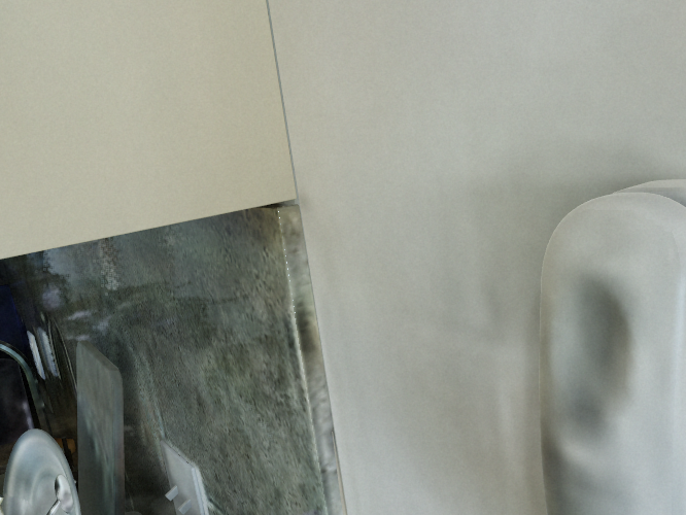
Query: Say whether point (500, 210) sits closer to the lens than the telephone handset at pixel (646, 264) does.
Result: no
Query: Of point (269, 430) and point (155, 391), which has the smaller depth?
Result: point (269, 430)
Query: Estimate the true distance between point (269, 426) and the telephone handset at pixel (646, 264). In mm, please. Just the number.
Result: 427
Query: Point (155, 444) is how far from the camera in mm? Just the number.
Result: 926
